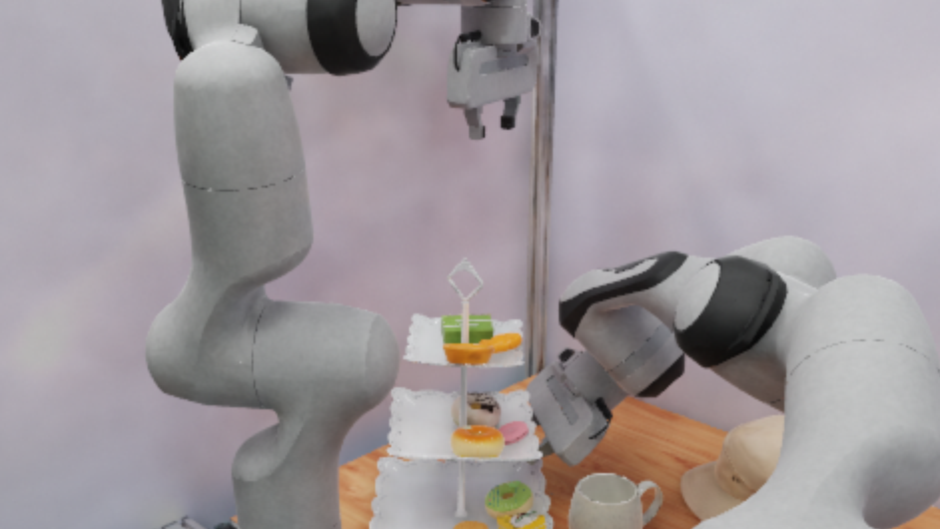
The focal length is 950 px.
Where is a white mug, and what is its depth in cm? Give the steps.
Pixel: (601, 508)
Edge pixels: (569, 509), (644, 525)
Size in the image = √((644 - 569)² + (525 - 509)²) = 77 px
Real size ≈ 9.8 cm
Depth = focal length × real size / size in the image = 950 × 9.8 / 77 = 120.9 cm
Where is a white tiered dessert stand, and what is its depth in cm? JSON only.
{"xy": [408, 508], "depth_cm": 133.2}
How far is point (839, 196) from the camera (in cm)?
130.5
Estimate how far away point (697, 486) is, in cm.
136.4
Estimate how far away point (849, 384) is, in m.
0.645
